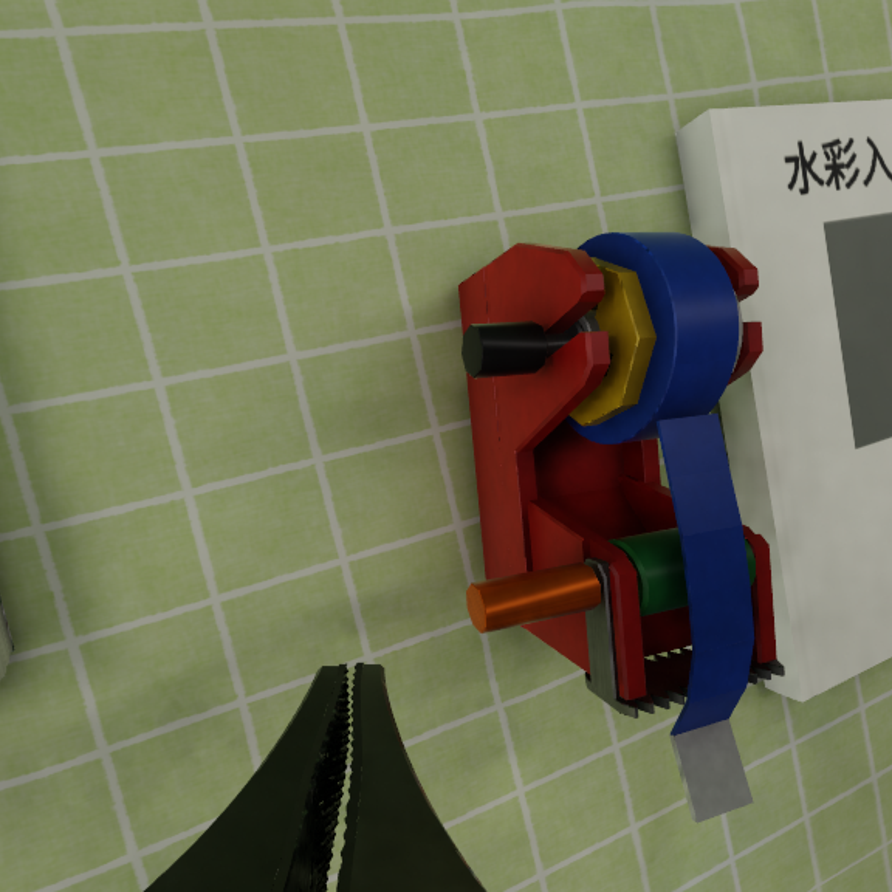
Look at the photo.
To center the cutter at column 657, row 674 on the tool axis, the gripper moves 86 millimetres right and 15 millimetres down.
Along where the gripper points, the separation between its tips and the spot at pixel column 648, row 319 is 39 millimetres.
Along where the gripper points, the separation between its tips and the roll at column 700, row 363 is 34 millimetres.
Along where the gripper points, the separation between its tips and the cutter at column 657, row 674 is 26 millimetres.
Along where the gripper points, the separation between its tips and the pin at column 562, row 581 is 21 millimetres.
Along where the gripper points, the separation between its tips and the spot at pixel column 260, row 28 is 125 millimetres.
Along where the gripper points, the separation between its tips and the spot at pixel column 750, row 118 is 157 millimetres.
